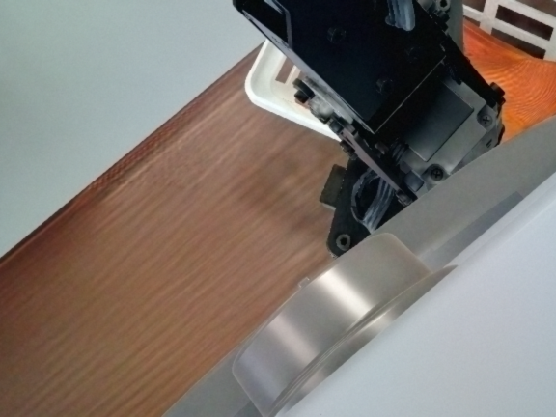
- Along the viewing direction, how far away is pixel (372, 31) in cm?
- 47.9 cm
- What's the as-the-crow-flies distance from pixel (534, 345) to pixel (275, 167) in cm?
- 50.9 cm
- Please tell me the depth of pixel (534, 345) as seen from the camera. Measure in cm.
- 26.2 cm
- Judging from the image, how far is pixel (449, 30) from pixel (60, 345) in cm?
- 24.3 cm
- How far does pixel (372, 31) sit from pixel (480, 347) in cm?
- 22.7 cm
